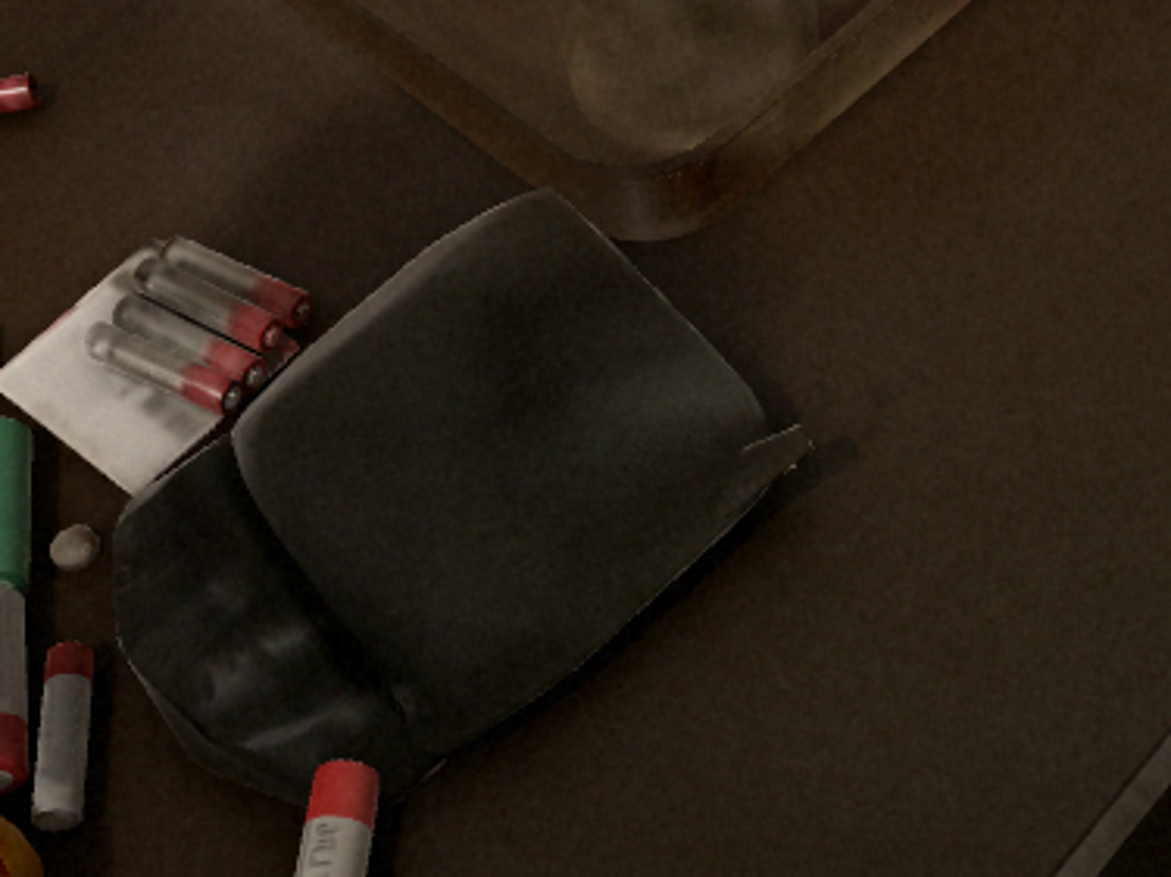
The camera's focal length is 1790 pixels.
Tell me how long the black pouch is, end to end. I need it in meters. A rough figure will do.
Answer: 0.15 meters
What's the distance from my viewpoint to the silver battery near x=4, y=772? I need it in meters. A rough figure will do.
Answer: 0.39 meters
